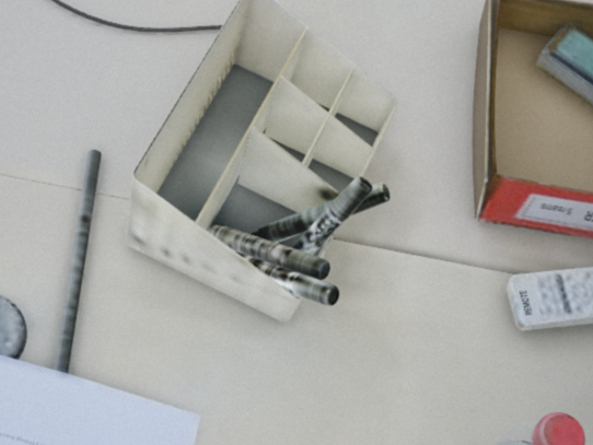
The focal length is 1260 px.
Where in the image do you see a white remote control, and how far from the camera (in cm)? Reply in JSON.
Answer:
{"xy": [560, 301], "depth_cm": 109.2}

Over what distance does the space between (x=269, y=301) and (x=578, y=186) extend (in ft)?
1.087

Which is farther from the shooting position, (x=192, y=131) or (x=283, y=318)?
(x=192, y=131)

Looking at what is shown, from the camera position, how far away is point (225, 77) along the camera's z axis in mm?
1161

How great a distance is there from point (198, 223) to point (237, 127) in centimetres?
17.4

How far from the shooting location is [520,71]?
4.009 feet

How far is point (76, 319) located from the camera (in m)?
1.023

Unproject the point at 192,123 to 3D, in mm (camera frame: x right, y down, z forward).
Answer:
(-92, -87, 1101)

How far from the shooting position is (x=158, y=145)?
3.280ft

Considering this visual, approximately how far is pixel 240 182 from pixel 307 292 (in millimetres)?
157

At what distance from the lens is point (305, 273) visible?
101.4 centimetres

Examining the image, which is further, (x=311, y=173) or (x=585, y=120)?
(x=585, y=120)

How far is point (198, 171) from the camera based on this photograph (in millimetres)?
1111

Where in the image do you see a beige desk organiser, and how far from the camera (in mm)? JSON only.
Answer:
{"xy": [272, 135], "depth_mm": 1134}

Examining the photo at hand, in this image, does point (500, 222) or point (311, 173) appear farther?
point (500, 222)

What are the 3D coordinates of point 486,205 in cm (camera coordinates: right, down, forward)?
(16.9, -1.6, 111.7)

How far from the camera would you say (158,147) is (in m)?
1.002

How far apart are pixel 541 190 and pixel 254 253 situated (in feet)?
0.845

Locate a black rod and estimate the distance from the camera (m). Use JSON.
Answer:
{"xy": [92, 171], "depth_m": 1.082}

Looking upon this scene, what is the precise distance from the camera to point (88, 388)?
39.09 inches
